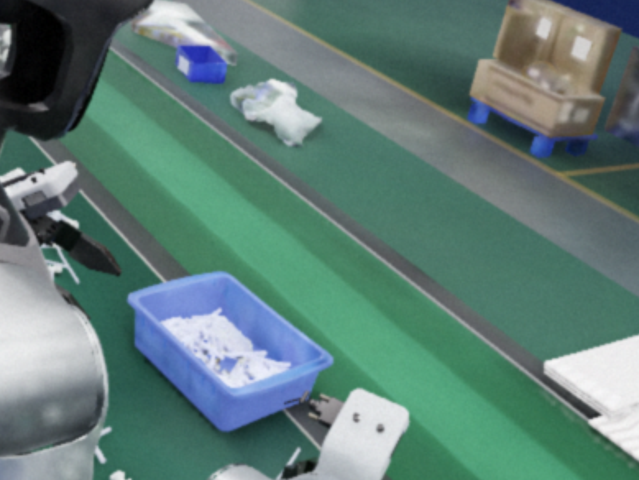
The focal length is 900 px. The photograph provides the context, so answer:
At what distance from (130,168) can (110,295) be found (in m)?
0.40

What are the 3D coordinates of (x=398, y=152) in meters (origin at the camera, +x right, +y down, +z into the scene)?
(0.162, -0.180, 1.830)

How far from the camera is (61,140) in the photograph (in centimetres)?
149.0

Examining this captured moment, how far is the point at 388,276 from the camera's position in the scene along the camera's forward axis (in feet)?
4.26

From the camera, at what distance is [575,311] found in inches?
52.90

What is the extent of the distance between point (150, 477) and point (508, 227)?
934mm

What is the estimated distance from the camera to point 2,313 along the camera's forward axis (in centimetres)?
44.7

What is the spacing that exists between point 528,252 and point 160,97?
77.6 centimetres

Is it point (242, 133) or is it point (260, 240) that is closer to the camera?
point (260, 240)

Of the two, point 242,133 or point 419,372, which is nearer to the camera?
point 419,372

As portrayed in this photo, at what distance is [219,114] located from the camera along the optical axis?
174.7 cm

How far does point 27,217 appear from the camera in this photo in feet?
2.74

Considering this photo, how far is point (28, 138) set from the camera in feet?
4.79

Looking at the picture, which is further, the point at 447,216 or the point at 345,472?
the point at 447,216

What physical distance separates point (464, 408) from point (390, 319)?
18.8 centimetres

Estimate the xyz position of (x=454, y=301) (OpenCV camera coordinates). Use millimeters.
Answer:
(191, 87, 1265)

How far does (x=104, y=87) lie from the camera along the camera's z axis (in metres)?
1.76
